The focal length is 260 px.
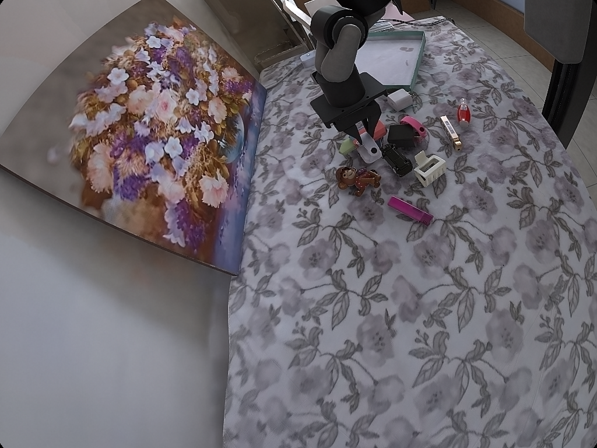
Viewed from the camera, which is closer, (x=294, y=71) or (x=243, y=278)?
(x=243, y=278)

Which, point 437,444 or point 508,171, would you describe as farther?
point 508,171

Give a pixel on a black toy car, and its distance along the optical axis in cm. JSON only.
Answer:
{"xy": [393, 153], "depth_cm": 43.4}

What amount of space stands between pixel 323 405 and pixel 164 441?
30.7cm

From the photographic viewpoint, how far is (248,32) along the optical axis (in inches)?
33.91

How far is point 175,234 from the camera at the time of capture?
0.401 meters

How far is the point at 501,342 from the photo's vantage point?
0.254 meters

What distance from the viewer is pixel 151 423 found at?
295mm

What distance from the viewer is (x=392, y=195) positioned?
1.416 feet

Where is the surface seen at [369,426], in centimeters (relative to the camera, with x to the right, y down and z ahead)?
(10.6, 29.9, 28.5)

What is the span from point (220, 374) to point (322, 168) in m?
0.513

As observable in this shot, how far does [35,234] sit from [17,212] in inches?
1.70

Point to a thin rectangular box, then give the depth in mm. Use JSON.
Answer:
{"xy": [444, 120], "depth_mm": 418}

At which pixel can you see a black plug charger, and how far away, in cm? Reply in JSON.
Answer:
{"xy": [399, 133], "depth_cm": 43.7}

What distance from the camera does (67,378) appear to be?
0.671 feet

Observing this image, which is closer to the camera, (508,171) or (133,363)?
(133,363)

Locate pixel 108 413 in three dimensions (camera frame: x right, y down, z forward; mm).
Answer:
(-293, 292, 236)

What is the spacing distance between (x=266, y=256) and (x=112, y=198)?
301 mm

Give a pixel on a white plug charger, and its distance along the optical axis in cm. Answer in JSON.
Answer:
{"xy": [397, 100], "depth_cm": 48.0}

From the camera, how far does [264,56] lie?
94.0 cm

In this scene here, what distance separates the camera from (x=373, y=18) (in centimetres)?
22.6

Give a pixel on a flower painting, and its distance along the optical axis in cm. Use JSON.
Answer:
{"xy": [132, 115], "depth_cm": 35.7}
